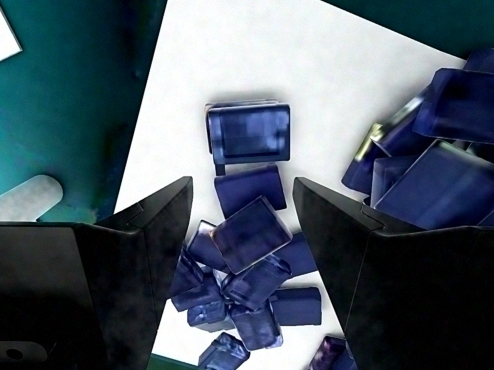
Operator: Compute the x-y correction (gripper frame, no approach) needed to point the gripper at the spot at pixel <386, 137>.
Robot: 8.5 centimetres right, 1.4 centimetres up
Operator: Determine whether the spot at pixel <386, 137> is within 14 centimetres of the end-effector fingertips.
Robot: Yes
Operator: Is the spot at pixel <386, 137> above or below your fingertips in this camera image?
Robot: Above
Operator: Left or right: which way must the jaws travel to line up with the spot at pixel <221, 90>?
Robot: left
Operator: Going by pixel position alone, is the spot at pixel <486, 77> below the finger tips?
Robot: No
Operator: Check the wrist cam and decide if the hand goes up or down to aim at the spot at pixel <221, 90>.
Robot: up
